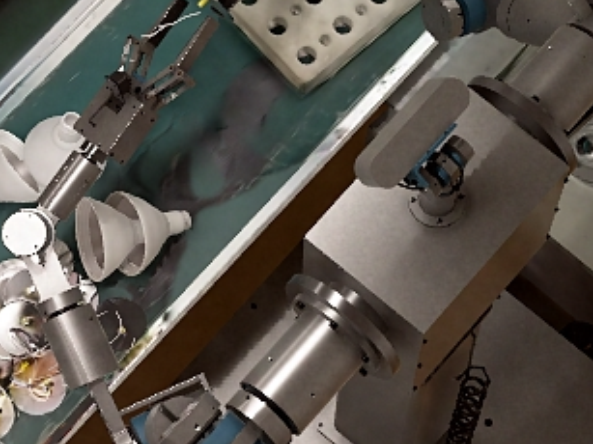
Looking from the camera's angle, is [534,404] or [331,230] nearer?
[331,230]

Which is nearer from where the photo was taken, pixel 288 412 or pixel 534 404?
pixel 288 412

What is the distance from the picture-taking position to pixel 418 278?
10.087ft

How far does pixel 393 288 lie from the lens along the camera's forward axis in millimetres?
3070

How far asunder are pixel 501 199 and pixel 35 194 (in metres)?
0.84

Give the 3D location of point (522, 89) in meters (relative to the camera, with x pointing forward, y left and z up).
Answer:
(3.211, -0.272, 0.159)

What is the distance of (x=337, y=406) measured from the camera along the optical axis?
3942mm

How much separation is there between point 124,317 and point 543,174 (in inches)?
32.19

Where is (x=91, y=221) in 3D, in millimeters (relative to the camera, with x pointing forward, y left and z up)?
(3732, 288, 1)

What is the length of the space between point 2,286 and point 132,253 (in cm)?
18.7

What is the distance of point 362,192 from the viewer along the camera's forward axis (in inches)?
122.36

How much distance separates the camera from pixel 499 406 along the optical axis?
408.8 centimetres

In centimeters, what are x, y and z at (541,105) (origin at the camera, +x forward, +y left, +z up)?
(319.9, -29.4, 14.0)

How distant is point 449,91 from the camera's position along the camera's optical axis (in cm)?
297.3

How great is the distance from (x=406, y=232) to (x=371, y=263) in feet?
0.18

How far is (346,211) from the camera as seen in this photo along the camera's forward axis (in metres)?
3.10

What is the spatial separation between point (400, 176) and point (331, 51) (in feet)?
2.88

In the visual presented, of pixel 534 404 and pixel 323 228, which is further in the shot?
pixel 534 404

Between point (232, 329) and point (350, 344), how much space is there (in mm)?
1028

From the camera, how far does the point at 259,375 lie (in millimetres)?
3094

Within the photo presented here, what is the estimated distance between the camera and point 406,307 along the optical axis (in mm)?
3063
